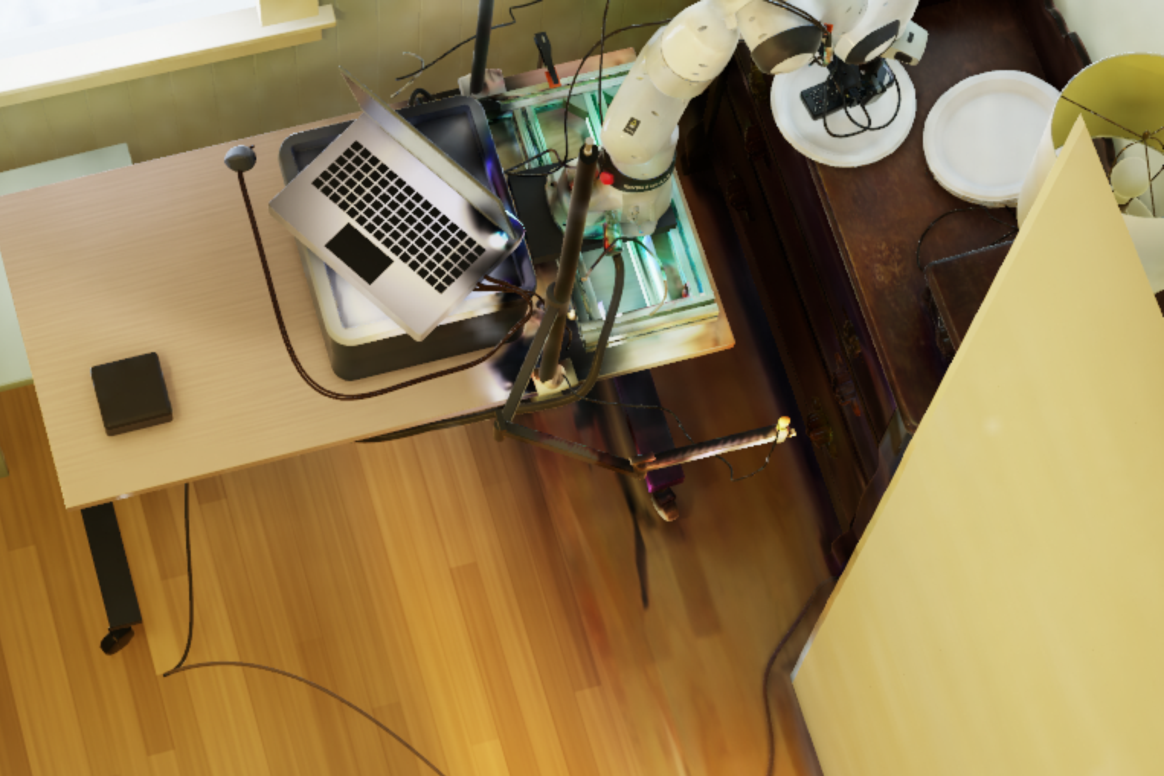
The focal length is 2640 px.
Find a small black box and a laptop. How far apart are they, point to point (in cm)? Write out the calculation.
Small black box: at (147, 400), depth ≈ 450.6 cm
Laptop: at (372, 194), depth ≈ 443.5 cm
Gap across the image ≈ 51.4 cm
Depth gap = 450.6 - 443.5 = 7.1 cm
Distance = √(gap across the image² + depth gap²) = √(51.4² + 7.1²) = 51.9 cm
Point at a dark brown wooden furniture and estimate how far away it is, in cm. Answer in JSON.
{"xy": [740, 189], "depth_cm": 531.5}
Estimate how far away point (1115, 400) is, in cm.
317.5
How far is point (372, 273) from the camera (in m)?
4.389
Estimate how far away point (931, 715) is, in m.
4.347
